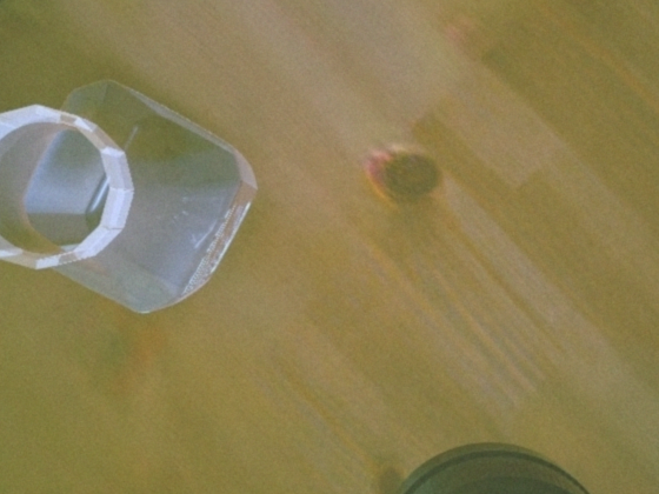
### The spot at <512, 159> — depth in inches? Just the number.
14.3

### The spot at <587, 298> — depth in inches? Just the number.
14.5

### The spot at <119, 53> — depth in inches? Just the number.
14.0

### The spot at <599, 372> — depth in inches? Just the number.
14.6

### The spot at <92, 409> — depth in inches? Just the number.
14.2

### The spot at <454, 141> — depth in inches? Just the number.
14.3

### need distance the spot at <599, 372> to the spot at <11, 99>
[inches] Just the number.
11.8

